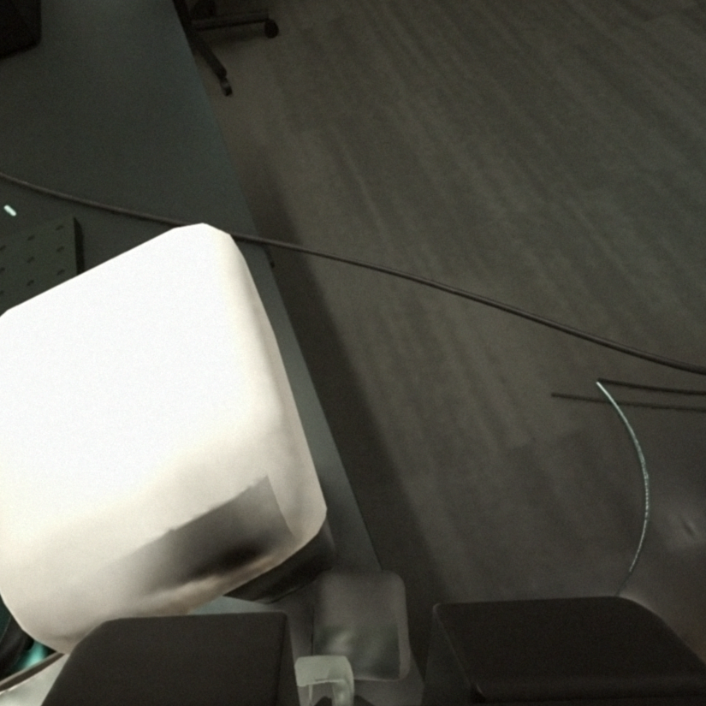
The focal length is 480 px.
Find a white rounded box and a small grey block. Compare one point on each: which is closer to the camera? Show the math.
White rounded box: at (88, 451), depth ≈ 7.7 cm
Small grey block: at (347, 615), depth ≈ 17.2 cm
Depths: 7.7 < 17.2
Closer to the camera: white rounded box
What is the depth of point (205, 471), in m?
0.076
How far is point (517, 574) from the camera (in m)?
0.888
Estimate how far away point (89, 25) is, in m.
0.575
